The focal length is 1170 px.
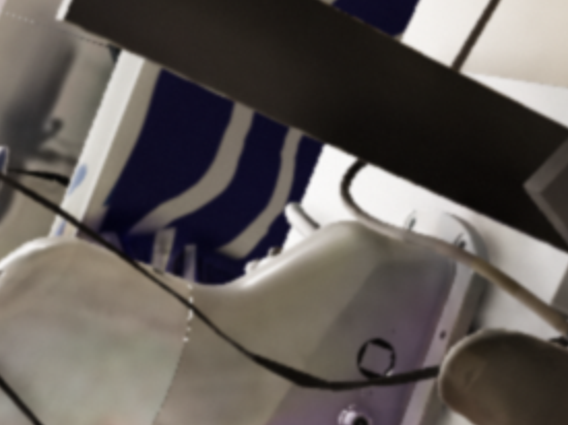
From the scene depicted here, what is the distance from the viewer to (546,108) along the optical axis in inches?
26.99

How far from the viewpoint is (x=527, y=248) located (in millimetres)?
641

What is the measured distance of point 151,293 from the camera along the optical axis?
64.5 cm

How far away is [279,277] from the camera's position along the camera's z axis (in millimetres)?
676

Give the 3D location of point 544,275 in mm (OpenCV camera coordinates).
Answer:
(140, 34, 615)

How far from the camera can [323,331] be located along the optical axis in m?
0.647

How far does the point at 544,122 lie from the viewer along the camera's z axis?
17.87 inches

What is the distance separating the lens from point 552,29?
2.604ft

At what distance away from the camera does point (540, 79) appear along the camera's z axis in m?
0.781

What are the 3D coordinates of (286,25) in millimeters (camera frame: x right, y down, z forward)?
(1, -66, 419)

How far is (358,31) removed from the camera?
0.427 meters
